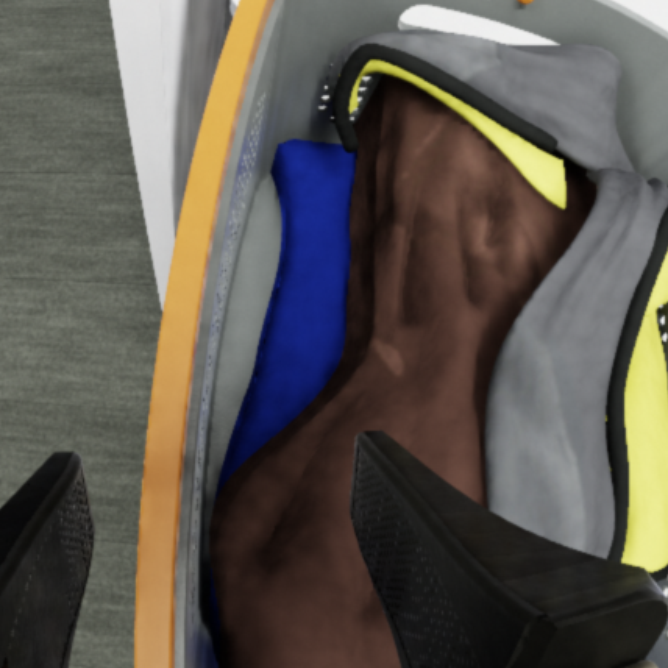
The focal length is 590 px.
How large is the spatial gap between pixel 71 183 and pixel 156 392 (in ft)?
3.760

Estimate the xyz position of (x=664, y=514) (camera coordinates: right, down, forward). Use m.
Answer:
(0.170, 0.088, 0.258)

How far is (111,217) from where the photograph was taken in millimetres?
1127

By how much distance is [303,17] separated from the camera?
261 millimetres

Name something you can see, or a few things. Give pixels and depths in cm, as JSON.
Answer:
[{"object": "grey yellow cloth", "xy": [581, 439], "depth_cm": 24.9}]

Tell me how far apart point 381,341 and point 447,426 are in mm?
58

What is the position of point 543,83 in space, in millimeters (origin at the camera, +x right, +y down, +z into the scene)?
(113, -128, 275)

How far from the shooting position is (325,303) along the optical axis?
1.157 ft

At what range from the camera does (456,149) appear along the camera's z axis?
11.48 inches

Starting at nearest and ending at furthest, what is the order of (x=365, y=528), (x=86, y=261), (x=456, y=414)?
(x=365, y=528), (x=456, y=414), (x=86, y=261)

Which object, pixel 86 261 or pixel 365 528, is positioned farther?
pixel 86 261

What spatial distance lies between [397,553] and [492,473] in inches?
5.84

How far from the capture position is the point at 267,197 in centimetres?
38.6

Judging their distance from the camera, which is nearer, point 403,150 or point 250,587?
point 250,587

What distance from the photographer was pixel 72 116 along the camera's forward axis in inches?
46.00

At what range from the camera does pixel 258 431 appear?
322 millimetres

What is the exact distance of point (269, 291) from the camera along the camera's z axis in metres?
0.369

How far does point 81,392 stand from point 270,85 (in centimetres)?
89.3
